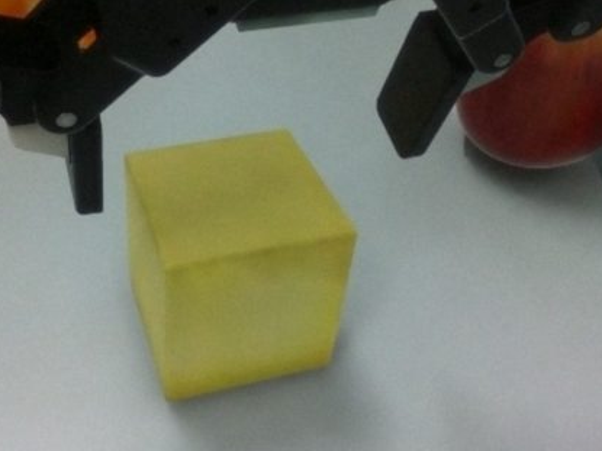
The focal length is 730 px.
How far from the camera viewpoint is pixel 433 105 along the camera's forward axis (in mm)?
193

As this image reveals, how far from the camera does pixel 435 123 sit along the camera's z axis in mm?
200

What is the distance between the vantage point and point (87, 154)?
0.158 metres

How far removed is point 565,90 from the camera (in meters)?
0.323

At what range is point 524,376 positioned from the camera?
0.887ft

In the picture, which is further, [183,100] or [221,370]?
[183,100]

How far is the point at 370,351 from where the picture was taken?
0.888ft

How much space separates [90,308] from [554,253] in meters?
0.193

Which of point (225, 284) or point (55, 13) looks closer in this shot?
point (55, 13)

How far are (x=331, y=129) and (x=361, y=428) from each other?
0.179 m

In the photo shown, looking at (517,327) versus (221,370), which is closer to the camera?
(221,370)

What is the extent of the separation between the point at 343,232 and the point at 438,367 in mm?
76

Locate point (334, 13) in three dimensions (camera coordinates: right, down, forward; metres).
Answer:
(0.006, -0.043, 0.149)

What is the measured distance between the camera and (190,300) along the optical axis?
8.42 inches

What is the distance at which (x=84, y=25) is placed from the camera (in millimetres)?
152

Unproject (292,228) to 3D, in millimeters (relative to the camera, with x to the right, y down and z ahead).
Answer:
(-3, 1, 220)

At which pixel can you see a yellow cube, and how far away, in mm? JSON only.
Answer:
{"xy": [215, 293], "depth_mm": 216}

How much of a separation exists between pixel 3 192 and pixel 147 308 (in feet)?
0.384
